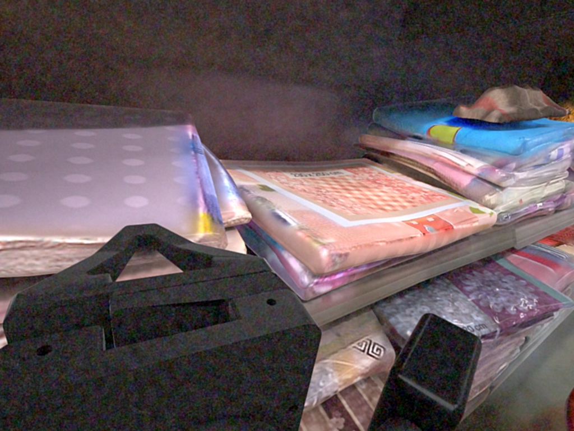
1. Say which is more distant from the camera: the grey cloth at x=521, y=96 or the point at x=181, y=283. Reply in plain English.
The grey cloth at x=521, y=96 is deeper.
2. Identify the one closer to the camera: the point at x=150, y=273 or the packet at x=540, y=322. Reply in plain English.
I'd say the point at x=150, y=273.
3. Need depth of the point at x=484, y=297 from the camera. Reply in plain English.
Approximately 59.9cm.
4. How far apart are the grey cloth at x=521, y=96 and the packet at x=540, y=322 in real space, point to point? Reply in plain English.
~40.2cm
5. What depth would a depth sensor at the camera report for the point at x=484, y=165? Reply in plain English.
Approximately 49.7cm.
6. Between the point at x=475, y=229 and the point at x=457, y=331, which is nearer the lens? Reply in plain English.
The point at x=457, y=331 is the nearer one.
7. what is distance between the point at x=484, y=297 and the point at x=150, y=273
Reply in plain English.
That's roughly 59.6cm.
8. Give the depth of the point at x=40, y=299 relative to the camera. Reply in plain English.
7.7cm, roughly.
